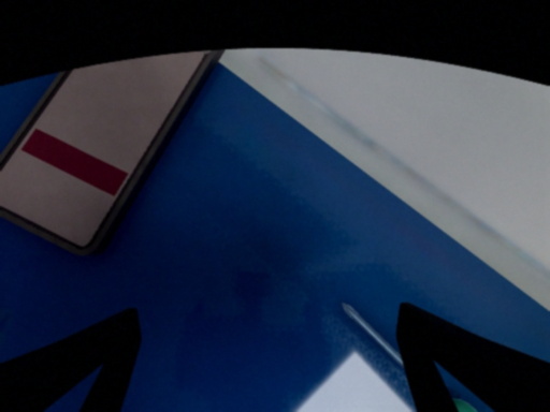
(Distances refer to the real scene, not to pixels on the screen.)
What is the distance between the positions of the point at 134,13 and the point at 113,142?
21.6 cm

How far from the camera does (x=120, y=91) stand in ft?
0.718

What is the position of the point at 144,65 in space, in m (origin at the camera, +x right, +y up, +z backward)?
(-0.080, 0.086, -0.224)

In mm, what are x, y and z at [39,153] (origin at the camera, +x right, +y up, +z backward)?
(-135, 30, -207)

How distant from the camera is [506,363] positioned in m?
0.072

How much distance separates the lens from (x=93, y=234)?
0.199 metres

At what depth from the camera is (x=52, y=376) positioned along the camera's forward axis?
3.11 inches

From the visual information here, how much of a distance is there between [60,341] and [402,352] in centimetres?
10.0

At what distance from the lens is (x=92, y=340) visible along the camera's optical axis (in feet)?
0.311

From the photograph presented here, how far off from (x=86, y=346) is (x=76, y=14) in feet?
0.314

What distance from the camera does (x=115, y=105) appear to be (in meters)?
0.217

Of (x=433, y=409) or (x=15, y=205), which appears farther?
(x=15, y=205)

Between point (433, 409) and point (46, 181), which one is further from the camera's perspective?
point (46, 181)

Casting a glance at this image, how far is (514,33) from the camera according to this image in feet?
0.055

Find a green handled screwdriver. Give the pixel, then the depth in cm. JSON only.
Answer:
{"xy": [366, 326], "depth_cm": 20.0}

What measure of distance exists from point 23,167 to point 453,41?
0.793ft

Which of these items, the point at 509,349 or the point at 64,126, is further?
the point at 64,126

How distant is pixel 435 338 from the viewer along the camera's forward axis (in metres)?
0.096
